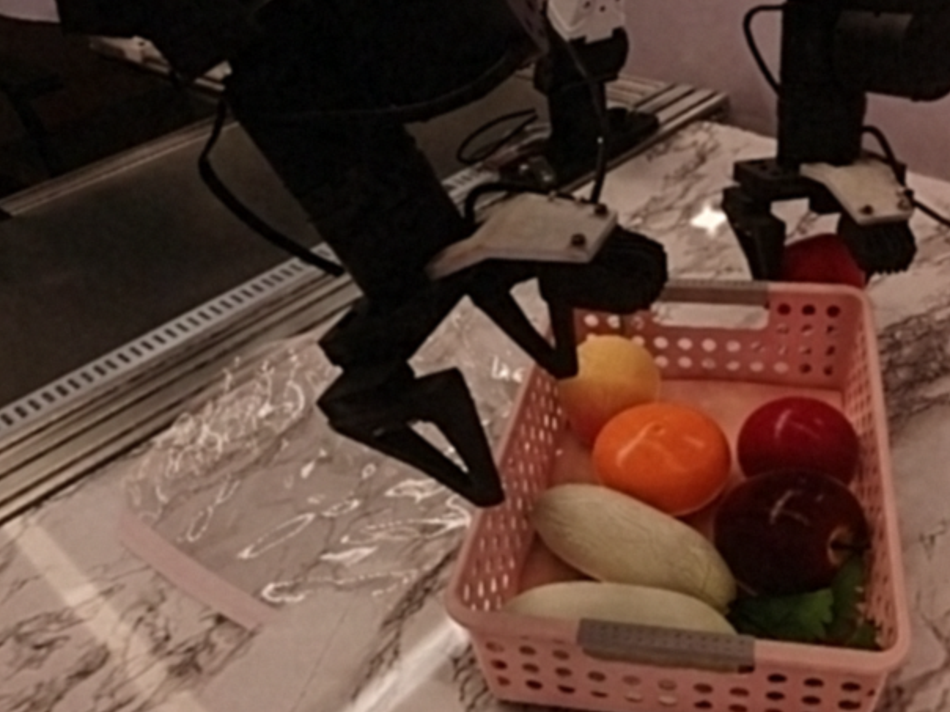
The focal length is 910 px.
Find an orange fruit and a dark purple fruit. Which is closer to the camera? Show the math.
Orange fruit: at (670, 455), depth ≈ 53.2 cm
Dark purple fruit: at (817, 511), depth ≈ 46.5 cm
Depths: 46.5 < 53.2
Answer: dark purple fruit
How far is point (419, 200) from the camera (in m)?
0.383
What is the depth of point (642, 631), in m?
0.403
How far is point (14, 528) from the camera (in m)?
0.614
